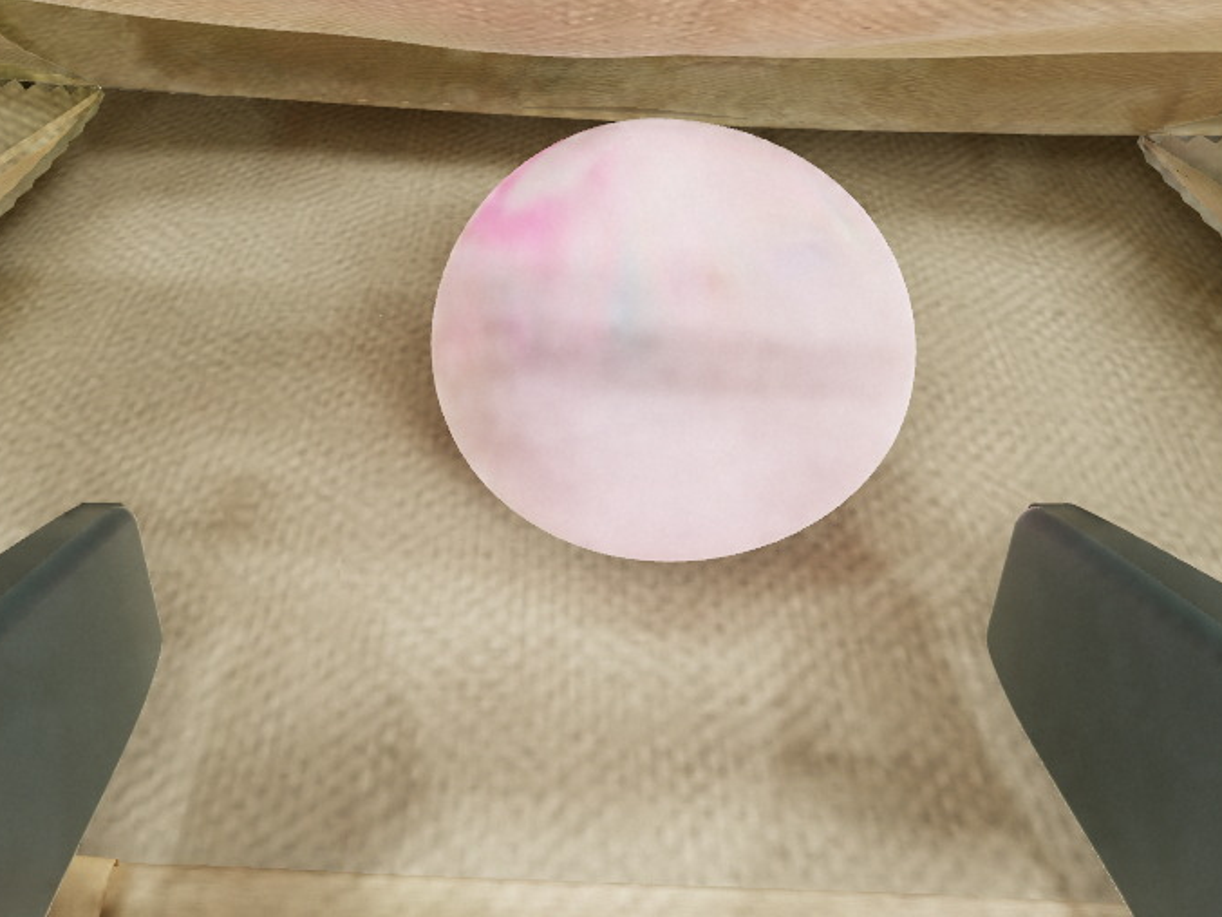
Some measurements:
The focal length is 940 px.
<question>What's the pink ball's width? Report lengths in centimeters. Number only.</question>
<answer>6.2</answer>
